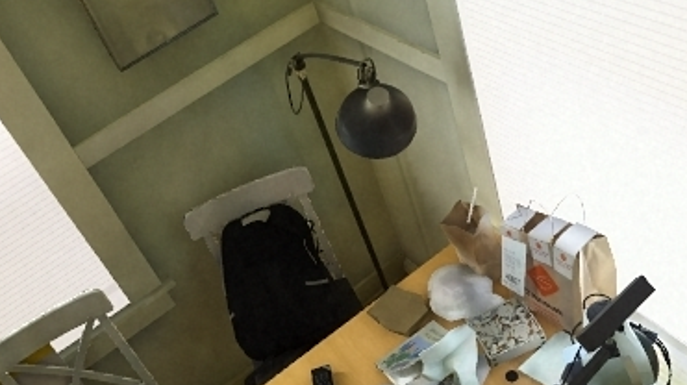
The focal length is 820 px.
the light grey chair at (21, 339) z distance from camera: 8.0 ft.
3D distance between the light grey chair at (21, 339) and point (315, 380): 3.1 ft.
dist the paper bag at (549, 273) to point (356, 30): 3.2 ft.
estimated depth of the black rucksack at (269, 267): 8.5 ft.
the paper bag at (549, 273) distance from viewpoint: 6.5 ft.
